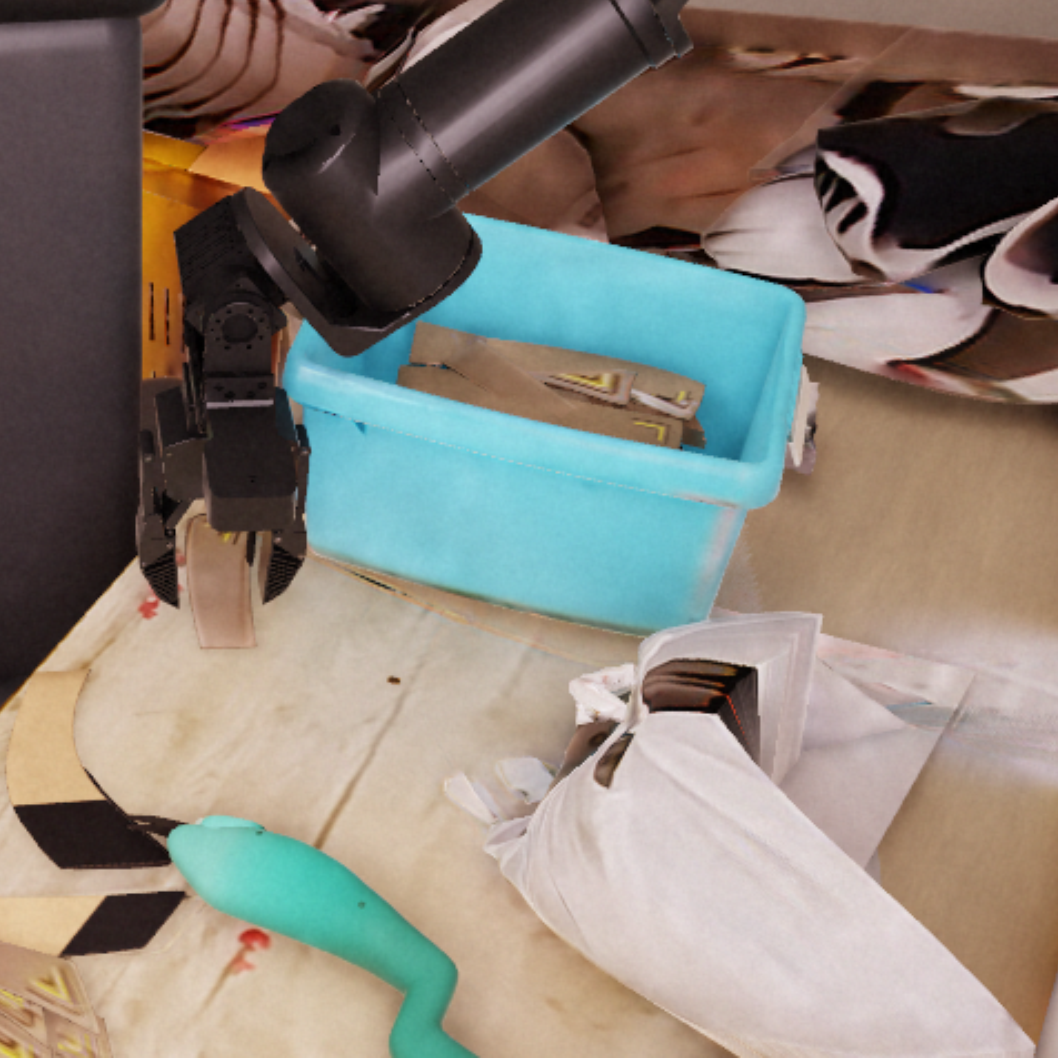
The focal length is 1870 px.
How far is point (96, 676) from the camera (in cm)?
116.3
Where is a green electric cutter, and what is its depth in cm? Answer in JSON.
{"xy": [218, 863], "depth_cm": 102.1}
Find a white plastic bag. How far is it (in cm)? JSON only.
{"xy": [754, 739], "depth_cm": 105.7}
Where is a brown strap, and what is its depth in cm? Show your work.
Location: (218, 581)
Edges: (187, 581), (250, 581)
Span in the image = 250 − 187 = 63 px
Real span ≈ 4.2 cm
Distance = focal length × real span / span in the image = 1870 × 4.2 / 63 = 124.7 cm
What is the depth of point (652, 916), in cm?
96.3
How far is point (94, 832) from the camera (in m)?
1.067
